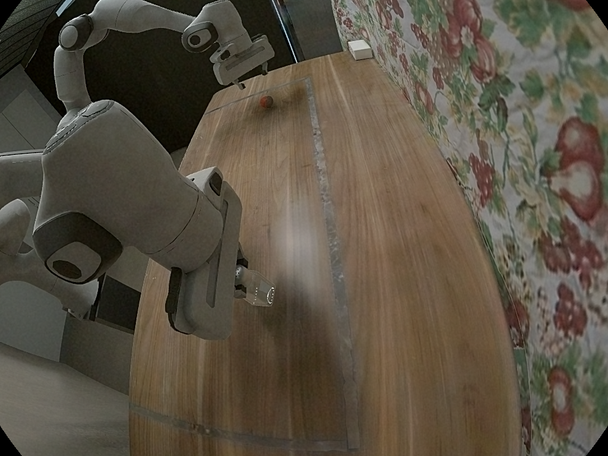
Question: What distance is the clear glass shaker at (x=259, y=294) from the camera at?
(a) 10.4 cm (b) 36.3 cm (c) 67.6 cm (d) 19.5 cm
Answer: b

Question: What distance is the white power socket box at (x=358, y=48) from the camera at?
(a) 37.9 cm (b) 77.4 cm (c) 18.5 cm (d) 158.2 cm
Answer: b

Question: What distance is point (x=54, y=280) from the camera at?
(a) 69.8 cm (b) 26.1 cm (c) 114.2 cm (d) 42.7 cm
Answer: d

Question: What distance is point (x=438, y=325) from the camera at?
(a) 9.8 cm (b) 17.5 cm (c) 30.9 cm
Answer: c

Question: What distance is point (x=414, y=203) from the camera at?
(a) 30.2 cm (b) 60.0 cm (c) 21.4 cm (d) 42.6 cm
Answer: d

